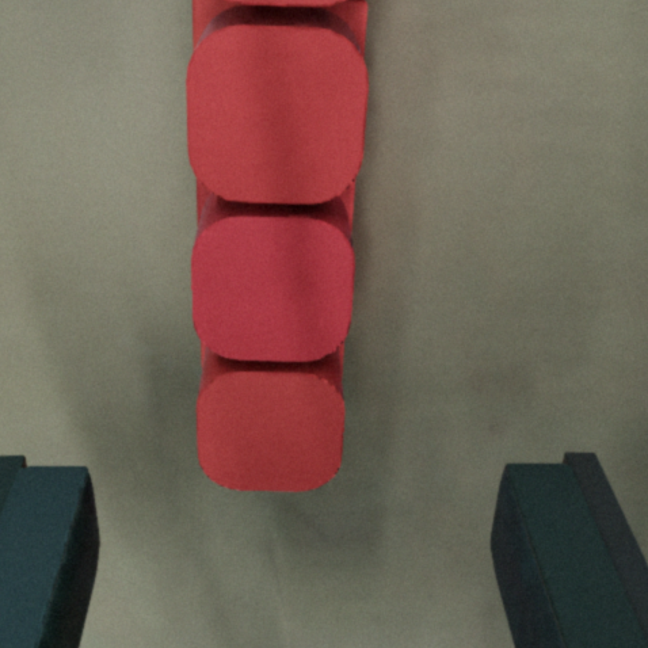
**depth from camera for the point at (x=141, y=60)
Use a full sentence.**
In camera coordinates, the point at (x=141, y=60) has a depth of 18.9 centimeters.

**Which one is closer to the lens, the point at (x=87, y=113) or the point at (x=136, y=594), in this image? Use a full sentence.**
In the depth comparison of the point at (x=87, y=113) and the point at (x=136, y=594), the closer one is the point at (x=87, y=113).

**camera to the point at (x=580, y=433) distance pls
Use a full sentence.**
The estimated depth of the point at (x=580, y=433) from the camera is 24.5 centimeters.

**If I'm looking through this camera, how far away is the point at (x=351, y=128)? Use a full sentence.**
From the lens, the point at (x=351, y=128) is about 13.9 centimeters away.

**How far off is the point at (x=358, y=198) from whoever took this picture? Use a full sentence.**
The distance between the lens and the point at (x=358, y=198) is 20.8 centimeters.

